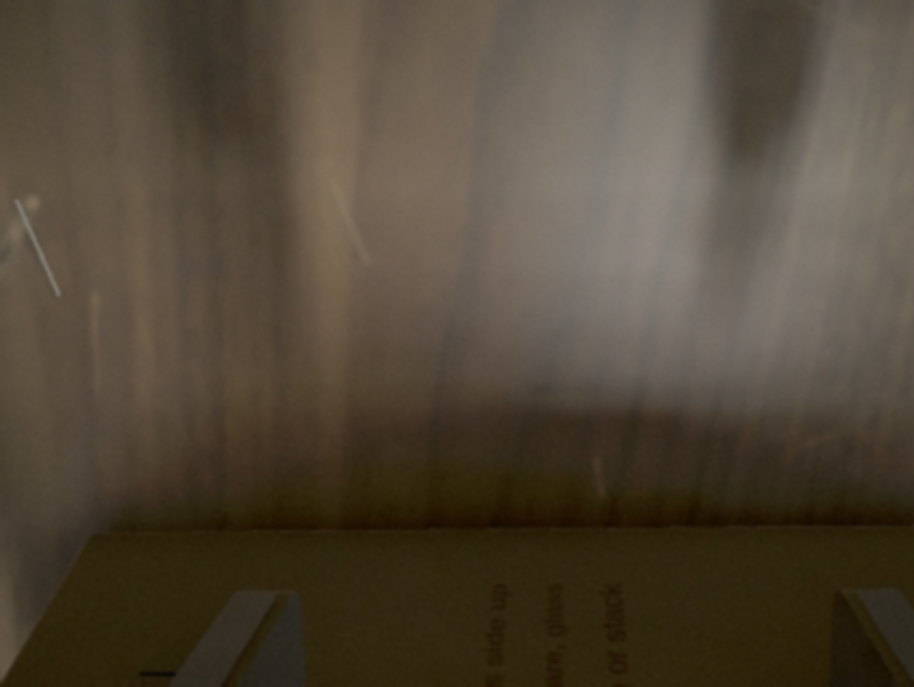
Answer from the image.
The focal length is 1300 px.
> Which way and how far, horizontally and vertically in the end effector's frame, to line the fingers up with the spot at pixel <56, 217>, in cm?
left 7.9 centimetres, up 4.8 centimetres
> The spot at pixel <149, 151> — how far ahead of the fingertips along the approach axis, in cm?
around 5.5 centimetres
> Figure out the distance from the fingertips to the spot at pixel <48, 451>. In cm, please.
around 11.1 centimetres
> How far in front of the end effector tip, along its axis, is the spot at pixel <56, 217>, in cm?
around 5.8 centimetres
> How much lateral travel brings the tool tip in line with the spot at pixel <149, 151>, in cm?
left 6.3 centimetres
